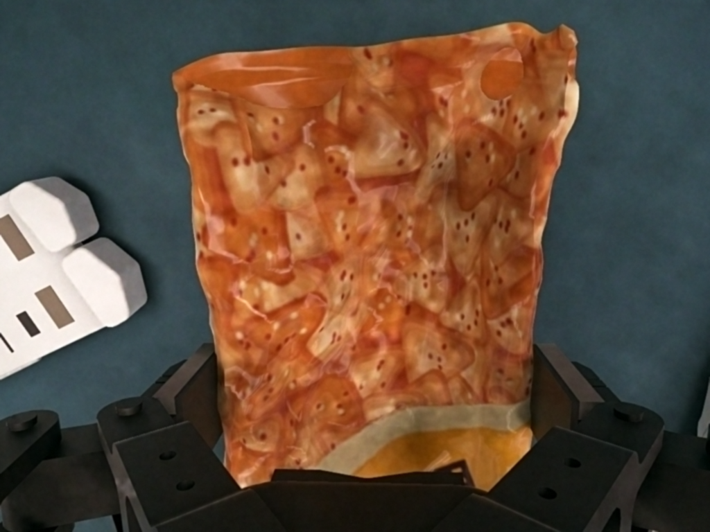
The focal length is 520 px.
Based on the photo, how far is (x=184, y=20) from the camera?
0.592ft

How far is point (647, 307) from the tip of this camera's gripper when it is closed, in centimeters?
11.1

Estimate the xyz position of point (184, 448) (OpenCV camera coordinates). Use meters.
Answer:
(-0.027, 0.028, 0.081)

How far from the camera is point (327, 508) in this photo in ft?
0.25

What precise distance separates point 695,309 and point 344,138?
0.15 metres

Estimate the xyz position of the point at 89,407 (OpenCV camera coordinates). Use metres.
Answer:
(-0.111, 0.059, 0.215)

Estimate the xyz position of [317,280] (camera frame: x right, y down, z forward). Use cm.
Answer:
(-0.9, 0.4, 12.9)

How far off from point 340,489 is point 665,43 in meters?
0.18

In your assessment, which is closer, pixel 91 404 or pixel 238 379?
pixel 238 379

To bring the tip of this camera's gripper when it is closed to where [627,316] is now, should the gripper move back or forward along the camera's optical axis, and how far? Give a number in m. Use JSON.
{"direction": "forward", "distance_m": 0.042}

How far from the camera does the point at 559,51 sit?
0.11m

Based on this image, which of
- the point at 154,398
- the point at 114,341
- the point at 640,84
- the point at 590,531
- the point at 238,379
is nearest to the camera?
the point at 590,531

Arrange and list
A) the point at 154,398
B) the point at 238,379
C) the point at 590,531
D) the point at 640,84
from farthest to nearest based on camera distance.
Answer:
the point at 640,84
the point at 238,379
the point at 154,398
the point at 590,531

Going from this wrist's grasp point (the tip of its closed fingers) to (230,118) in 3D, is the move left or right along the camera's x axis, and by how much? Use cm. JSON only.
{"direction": "left", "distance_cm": 3.6}

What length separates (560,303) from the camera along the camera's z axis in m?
0.19

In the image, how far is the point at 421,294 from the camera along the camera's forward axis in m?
0.14

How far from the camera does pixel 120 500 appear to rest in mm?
86

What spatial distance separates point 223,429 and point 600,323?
0.14m

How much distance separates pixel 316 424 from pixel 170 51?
0.451 ft

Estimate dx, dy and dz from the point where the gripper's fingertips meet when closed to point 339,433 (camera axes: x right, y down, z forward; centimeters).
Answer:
(-1.1, 1.9, 0.1)

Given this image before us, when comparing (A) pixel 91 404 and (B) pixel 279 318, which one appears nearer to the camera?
(B) pixel 279 318

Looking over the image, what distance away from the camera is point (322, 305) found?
13.0 centimetres

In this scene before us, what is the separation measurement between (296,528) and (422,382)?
85 mm

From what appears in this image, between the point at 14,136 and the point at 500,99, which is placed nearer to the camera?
the point at 500,99

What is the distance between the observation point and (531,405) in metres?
0.14

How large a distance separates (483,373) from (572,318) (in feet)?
0.25

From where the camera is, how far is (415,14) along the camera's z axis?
175 millimetres
